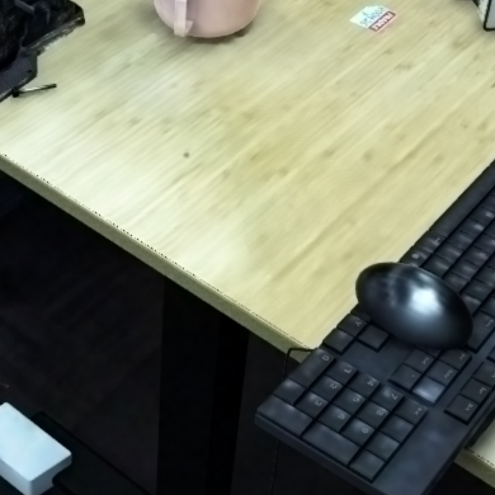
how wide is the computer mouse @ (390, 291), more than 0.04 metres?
yes
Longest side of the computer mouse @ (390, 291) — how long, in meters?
0.093 metres
